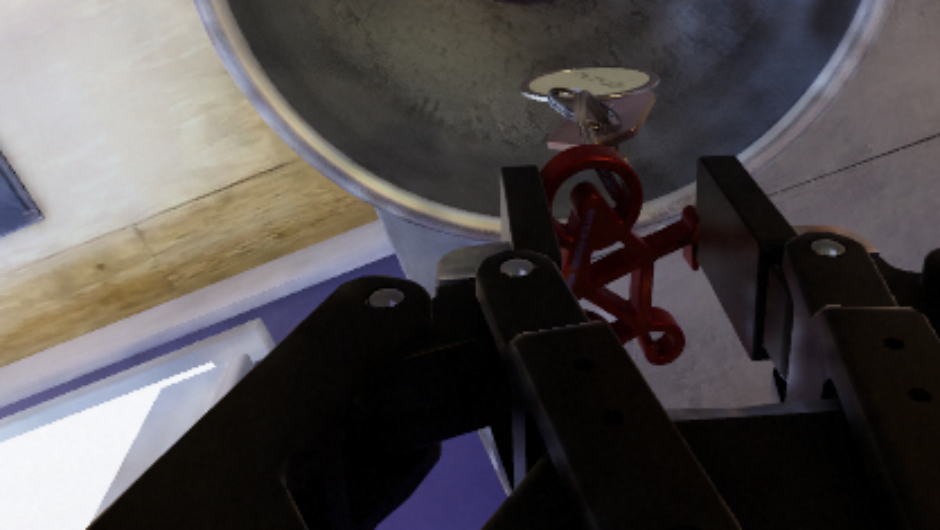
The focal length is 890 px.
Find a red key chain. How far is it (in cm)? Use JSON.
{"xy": [596, 129], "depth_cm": 18.3}
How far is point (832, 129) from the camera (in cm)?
34.3
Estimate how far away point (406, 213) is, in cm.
25.8
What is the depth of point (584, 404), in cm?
9.1
